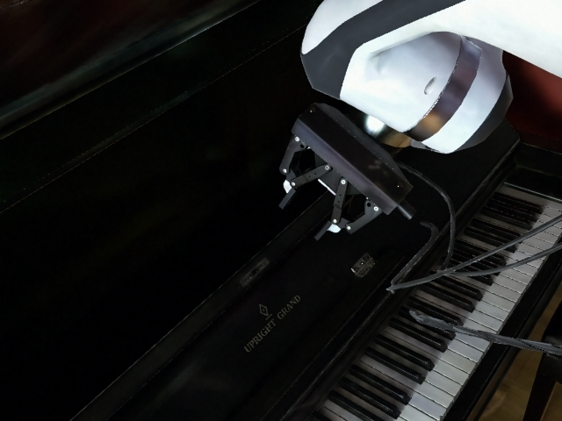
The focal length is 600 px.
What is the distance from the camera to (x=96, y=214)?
0.61 metres

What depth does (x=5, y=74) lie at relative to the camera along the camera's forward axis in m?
0.49

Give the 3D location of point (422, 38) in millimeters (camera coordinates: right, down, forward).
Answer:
(112, -137, 478)

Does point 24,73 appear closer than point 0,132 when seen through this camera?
No

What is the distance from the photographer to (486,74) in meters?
0.49

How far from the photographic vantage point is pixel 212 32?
25.13 inches

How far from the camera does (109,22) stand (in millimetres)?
559

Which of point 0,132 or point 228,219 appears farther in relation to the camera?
point 228,219

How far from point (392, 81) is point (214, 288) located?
0.44 meters

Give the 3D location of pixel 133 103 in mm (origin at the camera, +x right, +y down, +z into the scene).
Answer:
(-143, -105, 588)

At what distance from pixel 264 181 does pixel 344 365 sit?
0.30m

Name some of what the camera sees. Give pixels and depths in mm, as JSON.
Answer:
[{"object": "white piano key", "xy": [422, 389], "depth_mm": 866}]

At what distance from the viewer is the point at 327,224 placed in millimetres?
741

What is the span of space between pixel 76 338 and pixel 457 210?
675 millimetres

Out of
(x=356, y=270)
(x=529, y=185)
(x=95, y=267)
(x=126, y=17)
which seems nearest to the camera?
(x=126, y=17)

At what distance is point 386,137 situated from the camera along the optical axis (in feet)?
2.04

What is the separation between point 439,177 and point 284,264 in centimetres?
37.3

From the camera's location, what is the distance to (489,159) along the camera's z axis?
1.14 m
